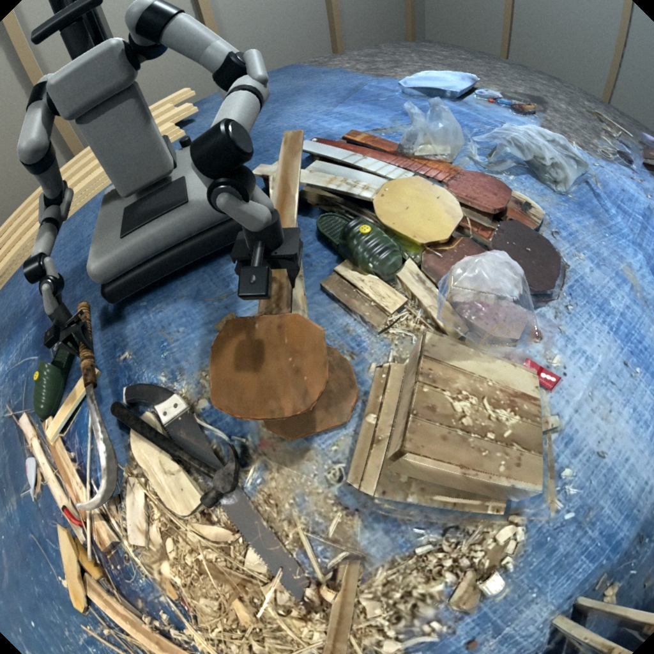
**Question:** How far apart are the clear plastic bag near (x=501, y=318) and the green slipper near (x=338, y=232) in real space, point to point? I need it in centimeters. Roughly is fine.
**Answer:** They're about 46 cm apart.

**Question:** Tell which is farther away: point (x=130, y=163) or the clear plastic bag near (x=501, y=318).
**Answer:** I'd go with point (x=130, y=163).

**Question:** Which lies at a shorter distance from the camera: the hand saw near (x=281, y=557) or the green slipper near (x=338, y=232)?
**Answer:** The hand saw is closer to the camera.

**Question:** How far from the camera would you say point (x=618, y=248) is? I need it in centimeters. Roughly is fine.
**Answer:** 67 cm.

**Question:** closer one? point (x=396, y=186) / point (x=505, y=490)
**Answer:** Point (x=505, y=490) is the nearer one.

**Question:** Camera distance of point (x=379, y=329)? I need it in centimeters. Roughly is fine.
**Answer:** Depth: 62 cm.

